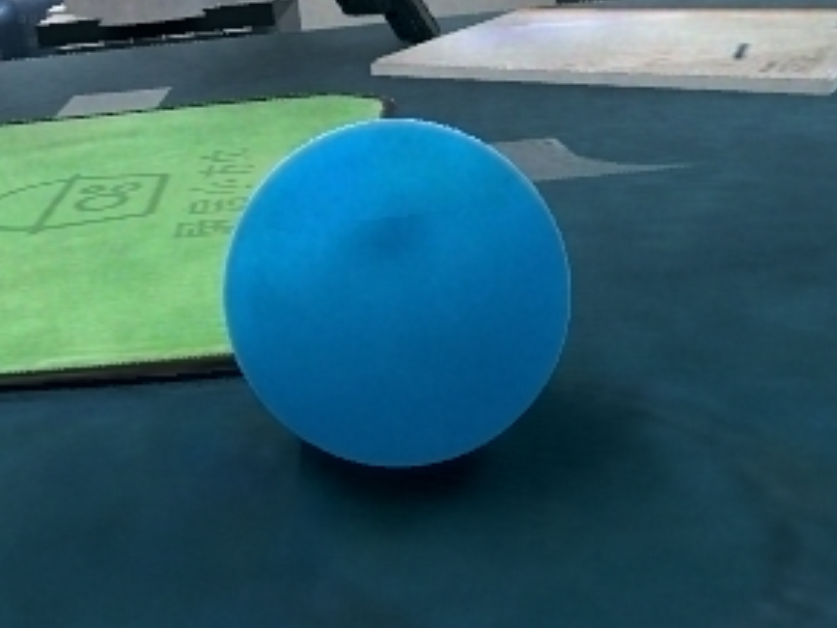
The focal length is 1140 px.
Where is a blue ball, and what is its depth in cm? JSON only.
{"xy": [406, 279], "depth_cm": 18.1}
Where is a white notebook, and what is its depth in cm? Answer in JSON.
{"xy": [618, 62], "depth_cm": 50.7}
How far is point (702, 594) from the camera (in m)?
0.169
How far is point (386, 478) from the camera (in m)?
0.210
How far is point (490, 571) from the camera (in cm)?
18.0
